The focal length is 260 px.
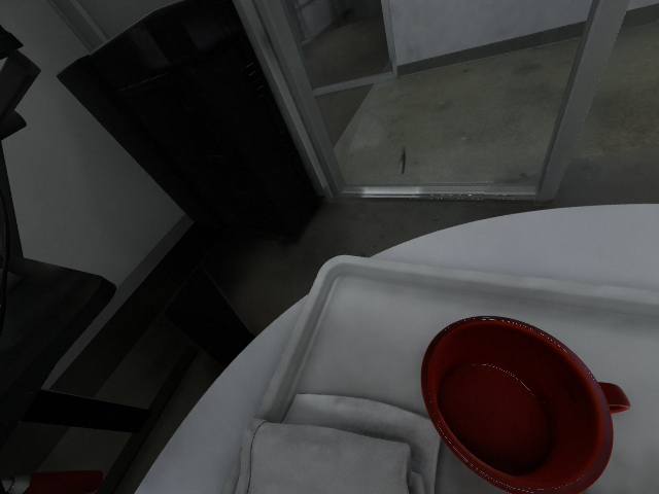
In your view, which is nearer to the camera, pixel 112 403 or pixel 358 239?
pixel 112 403

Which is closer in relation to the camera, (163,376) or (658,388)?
(658,388)

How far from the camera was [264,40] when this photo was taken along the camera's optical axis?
3.423ft

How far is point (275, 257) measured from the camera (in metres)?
1.513

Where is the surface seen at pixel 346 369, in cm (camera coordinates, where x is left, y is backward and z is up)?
(-1.7, -26.7, -12.6)

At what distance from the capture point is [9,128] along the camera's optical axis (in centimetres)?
39.2

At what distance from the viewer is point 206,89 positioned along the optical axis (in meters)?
0.961

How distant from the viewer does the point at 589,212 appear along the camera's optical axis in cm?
29.3

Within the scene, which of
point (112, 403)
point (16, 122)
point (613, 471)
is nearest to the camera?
point (613, 471)

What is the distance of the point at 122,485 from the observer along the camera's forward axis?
99.8 centimetres

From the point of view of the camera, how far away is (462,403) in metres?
0.216

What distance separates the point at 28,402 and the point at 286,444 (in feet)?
0.926

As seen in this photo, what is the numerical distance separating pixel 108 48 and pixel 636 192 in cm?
216.9

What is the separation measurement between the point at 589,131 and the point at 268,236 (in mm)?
1818

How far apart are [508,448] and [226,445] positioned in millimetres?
254

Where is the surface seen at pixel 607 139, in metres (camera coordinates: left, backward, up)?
(-1.336, -1.257, 0.518)

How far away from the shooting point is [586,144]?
127.9 cm
